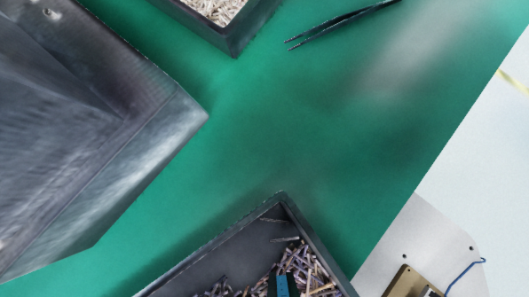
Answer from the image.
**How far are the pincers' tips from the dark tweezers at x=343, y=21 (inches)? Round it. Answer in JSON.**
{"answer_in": 9}

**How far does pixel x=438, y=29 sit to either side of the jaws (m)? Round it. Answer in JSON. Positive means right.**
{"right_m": 0.17}

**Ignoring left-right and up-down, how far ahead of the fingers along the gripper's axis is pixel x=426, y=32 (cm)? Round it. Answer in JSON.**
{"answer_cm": 6}

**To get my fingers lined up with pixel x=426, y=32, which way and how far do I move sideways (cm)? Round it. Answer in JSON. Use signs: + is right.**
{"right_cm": 15}

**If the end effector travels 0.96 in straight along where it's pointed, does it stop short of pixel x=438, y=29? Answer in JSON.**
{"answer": true}

